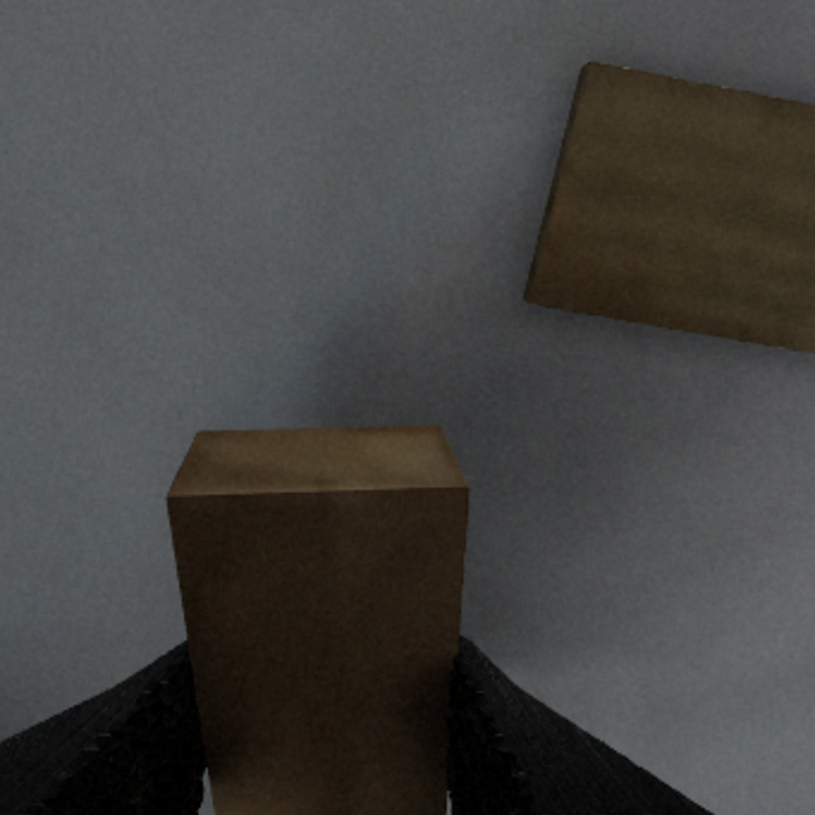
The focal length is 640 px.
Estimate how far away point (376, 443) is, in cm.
11.7
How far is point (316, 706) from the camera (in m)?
0.119
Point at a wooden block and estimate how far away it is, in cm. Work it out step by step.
Pixel: (326, 589)
Endpoints: (191, 664), (454, 656)
Apparent size = √((454 - 191)² + (664 - 656)²) = 263 px
Real size ≈ 4.7 cm
Depth = focal length · real size / apparent size = 640 · 4.7 / 263 = 11.4 cm
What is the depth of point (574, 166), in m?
0.130
